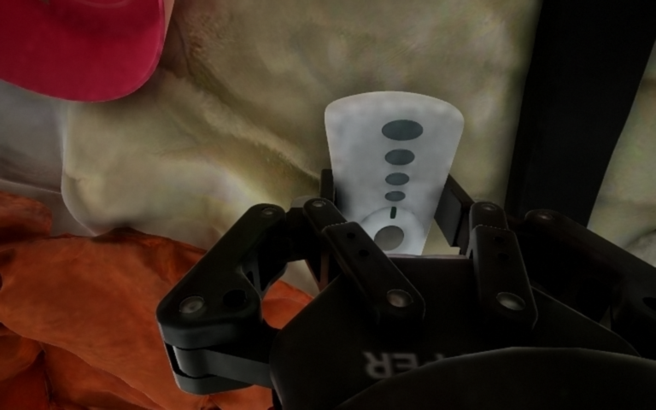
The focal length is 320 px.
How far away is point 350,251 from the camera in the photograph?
0.088 metres

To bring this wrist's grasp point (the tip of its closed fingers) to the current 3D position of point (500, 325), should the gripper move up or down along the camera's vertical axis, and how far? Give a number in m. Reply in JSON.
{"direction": "down", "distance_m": 0.037}

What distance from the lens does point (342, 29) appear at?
0.471 ft

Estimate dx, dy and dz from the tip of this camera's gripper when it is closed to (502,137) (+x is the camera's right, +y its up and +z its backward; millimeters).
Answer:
(74, 29, -18)

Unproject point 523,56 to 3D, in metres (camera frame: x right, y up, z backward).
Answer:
(0.100, 0.076, -0.162)

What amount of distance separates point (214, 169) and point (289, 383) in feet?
0.500

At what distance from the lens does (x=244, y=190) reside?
19.6 cm

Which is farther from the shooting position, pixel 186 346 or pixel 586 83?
pixel 586 83

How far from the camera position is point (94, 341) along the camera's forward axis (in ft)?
0.586

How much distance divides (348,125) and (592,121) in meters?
0.136

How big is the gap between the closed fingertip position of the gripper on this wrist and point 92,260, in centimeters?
16.2

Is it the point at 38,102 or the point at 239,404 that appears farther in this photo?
the point at 239,404

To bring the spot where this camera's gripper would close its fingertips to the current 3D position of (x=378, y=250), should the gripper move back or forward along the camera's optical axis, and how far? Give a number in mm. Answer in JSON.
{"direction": "back", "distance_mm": 82}

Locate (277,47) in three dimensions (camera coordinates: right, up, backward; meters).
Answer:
(-0.024, 0.075, -0.151)

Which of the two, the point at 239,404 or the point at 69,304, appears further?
the point at 239,404

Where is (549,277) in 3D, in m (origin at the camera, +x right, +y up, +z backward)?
(0.085, -0.028, -0.121)

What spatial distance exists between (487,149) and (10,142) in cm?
27.2

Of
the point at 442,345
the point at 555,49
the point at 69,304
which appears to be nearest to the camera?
the point at 442,345

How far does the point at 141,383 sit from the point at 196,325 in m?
0.176

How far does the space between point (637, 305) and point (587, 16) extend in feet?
0.433

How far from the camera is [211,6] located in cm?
14.3

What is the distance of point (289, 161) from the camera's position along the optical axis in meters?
0.172

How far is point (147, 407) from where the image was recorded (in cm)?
23.4

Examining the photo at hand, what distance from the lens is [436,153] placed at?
14.0 centimetres

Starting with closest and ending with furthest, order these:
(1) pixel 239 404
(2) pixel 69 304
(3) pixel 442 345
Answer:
1. (3) pixel 442 345
2. (2) pixel 69 304
3. (1) pixel 239 404

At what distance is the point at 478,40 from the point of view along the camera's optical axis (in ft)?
0.493

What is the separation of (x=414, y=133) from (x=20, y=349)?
0.257 m
